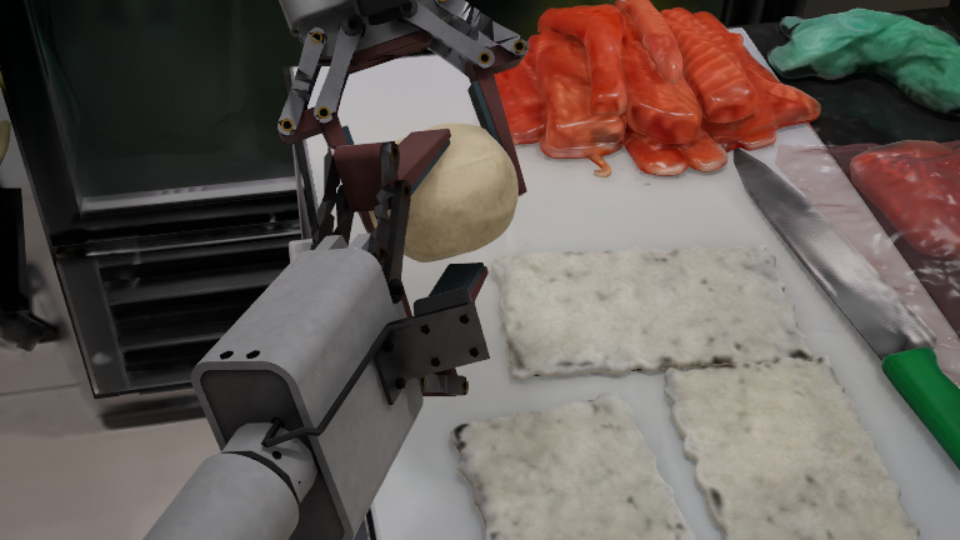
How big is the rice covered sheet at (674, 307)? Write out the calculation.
Real size ≈ 19.2 cm
Endpoints: (504, 316), (792, 301)
Apparent size = √((792 - 504)² + (316 - 301)²) = 288 px
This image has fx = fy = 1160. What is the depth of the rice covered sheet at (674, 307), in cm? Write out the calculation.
Distance = focal length × real size / apparent size = 1160 × 19.2 / 288 = 77.3 cm
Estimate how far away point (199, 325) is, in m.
1.770
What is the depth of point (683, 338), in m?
0.740
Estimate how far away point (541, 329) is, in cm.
74.3
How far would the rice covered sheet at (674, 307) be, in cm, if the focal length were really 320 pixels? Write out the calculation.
Distance = focal length × real size / apparent size = 320 × 19.2 / 288 = 21.3 cm
